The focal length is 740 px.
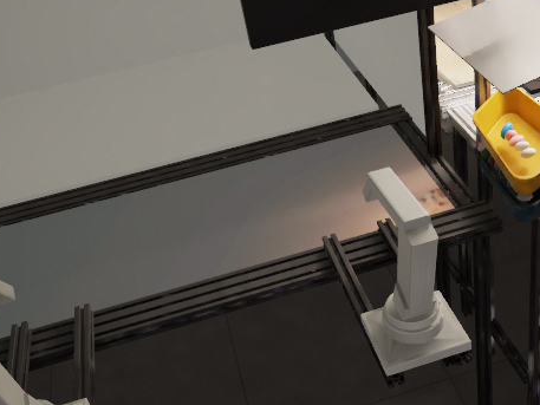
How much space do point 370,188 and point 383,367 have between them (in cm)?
30.4

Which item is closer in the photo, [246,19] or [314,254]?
[246,19]

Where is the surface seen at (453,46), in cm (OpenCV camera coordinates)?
(36.6, -31.3, 145.6)

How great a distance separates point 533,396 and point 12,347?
1.313 m

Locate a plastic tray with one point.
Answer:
(532,214)

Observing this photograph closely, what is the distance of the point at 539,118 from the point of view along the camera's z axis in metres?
1.627

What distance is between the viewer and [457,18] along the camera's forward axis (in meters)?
1.541

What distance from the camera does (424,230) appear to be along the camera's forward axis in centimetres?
106.0

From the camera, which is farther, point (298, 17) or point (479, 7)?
point (479, 7)

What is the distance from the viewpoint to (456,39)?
1.473 metres

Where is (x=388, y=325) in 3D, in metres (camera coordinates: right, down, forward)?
(0.200, 0.208, 1.237)

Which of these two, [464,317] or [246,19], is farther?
[464,317]

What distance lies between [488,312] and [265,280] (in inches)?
22.59

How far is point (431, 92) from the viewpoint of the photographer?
1711 millimetres

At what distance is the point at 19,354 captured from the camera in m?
1.448

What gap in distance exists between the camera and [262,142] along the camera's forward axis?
2015mm

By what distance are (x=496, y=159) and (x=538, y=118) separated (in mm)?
160

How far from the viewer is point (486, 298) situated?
1.704 meters
